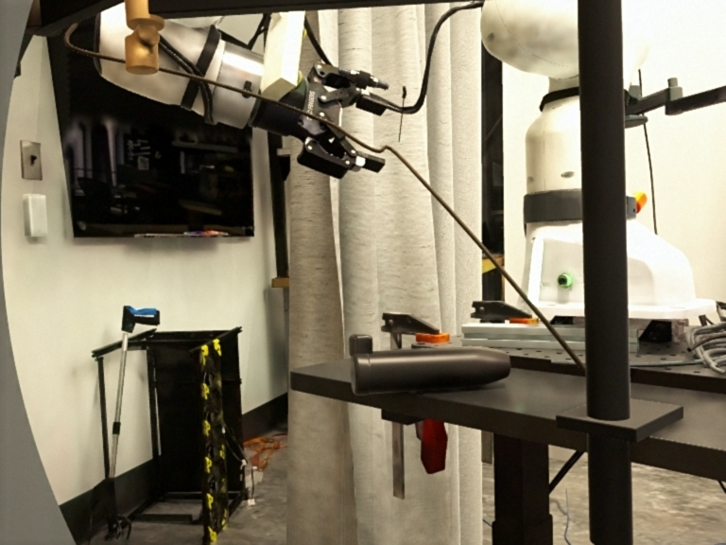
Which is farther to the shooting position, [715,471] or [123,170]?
[123,170]

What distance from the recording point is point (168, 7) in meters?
0.488

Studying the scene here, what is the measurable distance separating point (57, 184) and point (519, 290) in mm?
1889

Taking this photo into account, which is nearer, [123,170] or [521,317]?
[521,317]

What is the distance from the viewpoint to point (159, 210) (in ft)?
8.309

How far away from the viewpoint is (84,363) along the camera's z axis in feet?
7.208

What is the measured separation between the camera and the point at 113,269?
2.336 m

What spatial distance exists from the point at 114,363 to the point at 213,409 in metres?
0.419

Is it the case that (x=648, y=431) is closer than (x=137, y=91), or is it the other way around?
(x=648, y=431)

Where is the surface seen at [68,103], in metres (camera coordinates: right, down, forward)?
(-0.915, -0.524, 2.105)

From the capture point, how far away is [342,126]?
128.7 centimetres

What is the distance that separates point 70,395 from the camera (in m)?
2.136

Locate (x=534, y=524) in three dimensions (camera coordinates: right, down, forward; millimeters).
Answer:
(228, 335, 899)

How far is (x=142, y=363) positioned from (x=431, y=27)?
1.631m

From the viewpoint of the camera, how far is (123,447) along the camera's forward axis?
93.46 inches

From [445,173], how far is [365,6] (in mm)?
1009

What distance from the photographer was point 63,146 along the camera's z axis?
208.5 centimetres

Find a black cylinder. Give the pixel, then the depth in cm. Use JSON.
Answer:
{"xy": [388, 379], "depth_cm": 61.5}
